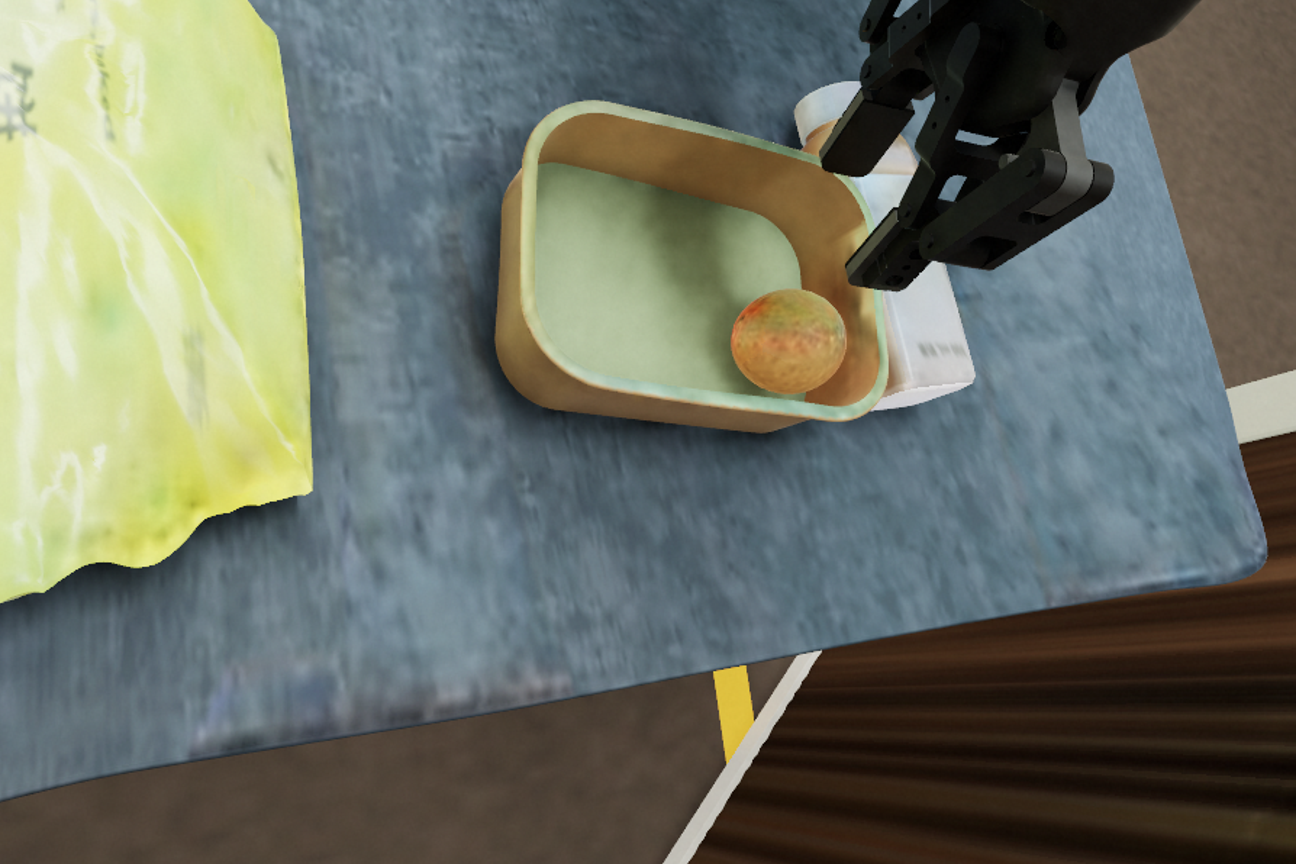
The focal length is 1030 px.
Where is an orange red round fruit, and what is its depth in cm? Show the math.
Location: (805, 329)
Edge pixels: (730, 341), (846, 341)
Size in the image = 846 - 730 = 116 px
Real size ≈ 5.0 cm
Depth = focal length × real size / size in the image = 1030 × 5.0 / 116 = 44.4 cm
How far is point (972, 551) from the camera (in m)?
0.503
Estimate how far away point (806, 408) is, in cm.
41.6
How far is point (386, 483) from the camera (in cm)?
38.4
